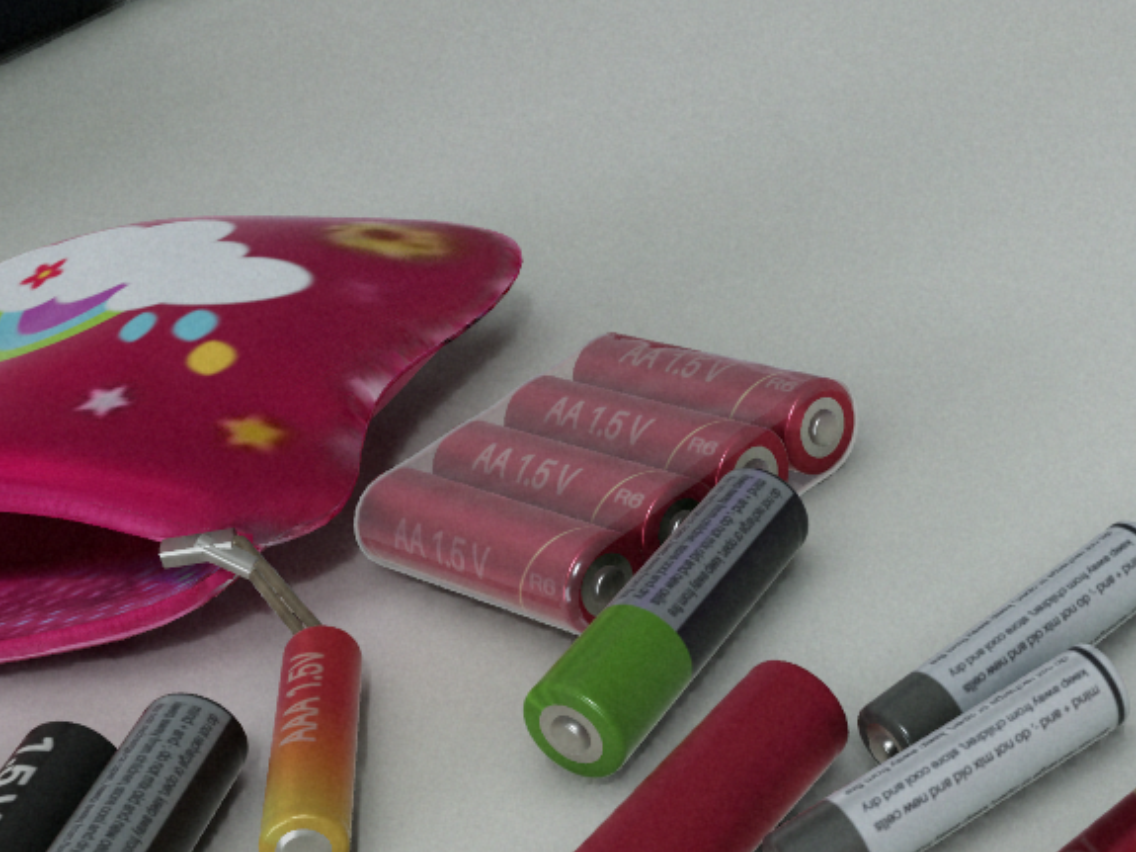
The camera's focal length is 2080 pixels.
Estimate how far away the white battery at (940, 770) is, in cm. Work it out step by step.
True size ≈ 1.0 cm
Opposite edges: (921, 739), (972, 820)
Apparent size = √((972 − 921)² + (820 − 739)²) = 96 px
Distance = focal length × true size ÷ apparent size = 2080 × 1.0 ÷ 96 = 21.7 cm
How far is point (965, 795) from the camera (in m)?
0.22
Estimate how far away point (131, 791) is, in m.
0.24
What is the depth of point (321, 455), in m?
0.30
